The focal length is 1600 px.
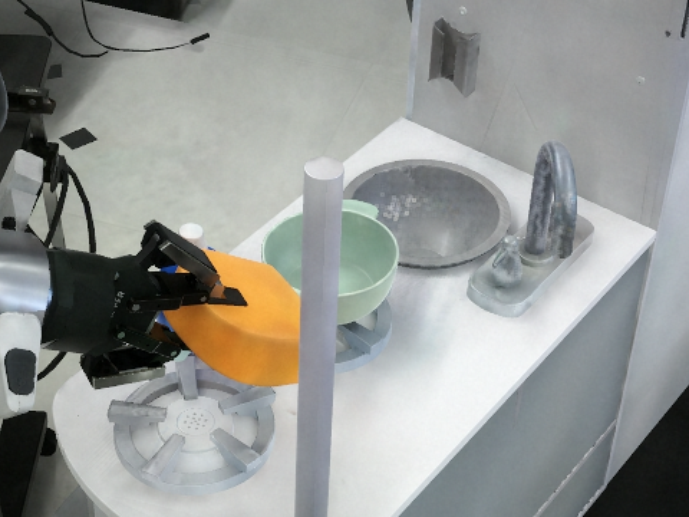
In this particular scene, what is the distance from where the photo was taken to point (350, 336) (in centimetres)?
138.8

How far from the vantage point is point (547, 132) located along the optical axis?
5.140 ft

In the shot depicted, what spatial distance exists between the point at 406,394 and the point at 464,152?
0.355 meters

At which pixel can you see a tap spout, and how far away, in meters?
[556,170], 1.351 meters

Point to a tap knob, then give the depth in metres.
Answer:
(510, 277), 1.437 metres

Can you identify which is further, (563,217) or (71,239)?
(71,239)

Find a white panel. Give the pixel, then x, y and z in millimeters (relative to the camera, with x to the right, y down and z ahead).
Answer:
(415, 10), at (70, -245, 1588)

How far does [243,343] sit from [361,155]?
0.467 metres

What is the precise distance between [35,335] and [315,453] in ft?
0.719

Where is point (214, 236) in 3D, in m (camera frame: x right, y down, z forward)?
(-0.232, -0.040, 2.859)

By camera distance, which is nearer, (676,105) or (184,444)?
(184,444)

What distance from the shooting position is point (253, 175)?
299.0 centimetres

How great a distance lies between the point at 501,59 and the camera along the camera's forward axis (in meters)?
1.553

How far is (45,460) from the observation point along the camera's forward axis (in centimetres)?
245.6

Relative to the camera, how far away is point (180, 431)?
1297 millimetres

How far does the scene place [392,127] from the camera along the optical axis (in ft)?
5.447

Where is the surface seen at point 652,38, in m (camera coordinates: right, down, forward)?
(0.275, -0.197, 1.435)

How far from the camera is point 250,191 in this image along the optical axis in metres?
2.955

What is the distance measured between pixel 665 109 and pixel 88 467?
0.612 meters

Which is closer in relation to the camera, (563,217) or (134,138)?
(563,217)
